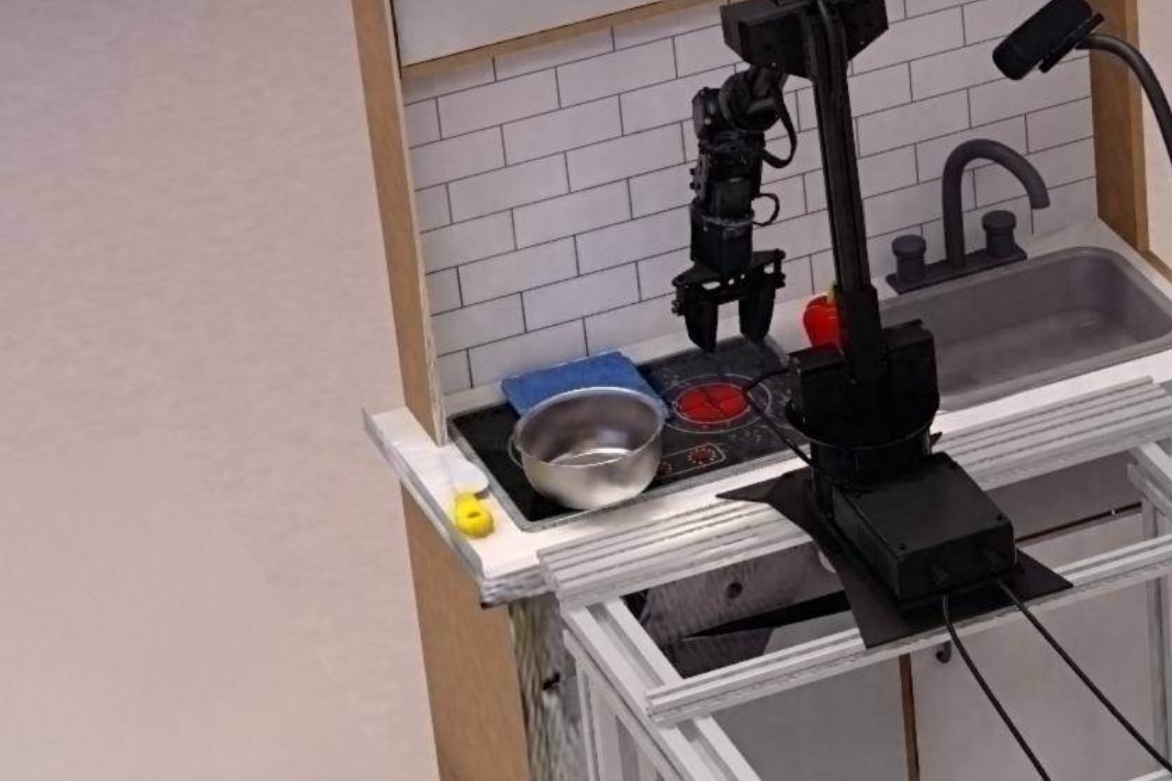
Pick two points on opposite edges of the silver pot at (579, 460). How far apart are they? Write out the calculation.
Physical span ~ 11.0 cm
Edges: (515, 447), (661, 447)
Span in pixels = 661 - 515 = 146 px
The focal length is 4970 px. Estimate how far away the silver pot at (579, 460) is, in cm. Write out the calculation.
Depth = focal length * physical span / span in pixels = 4970 * 11.0 / 146 = 374.5 cm
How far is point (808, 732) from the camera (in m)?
3.842
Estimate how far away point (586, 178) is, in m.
3.885
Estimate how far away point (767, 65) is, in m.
3.456
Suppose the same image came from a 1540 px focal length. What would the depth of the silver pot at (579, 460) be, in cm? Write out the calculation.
Depth = focal length * physical span / span in pixels = 1540 * 11.0 / 146 = 116.0 cm
